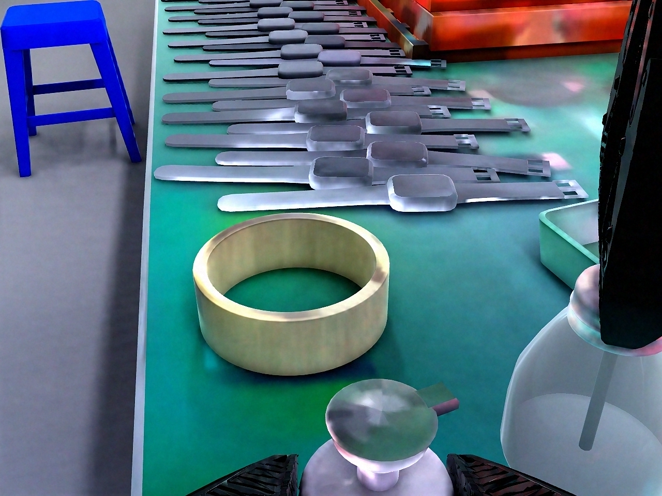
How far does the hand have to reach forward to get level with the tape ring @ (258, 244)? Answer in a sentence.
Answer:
In the pointing direction, the distance still to close between the jaws and the tape ring @ (258, 244) is 0.220 metres.
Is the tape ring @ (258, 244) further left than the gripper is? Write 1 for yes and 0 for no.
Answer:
1
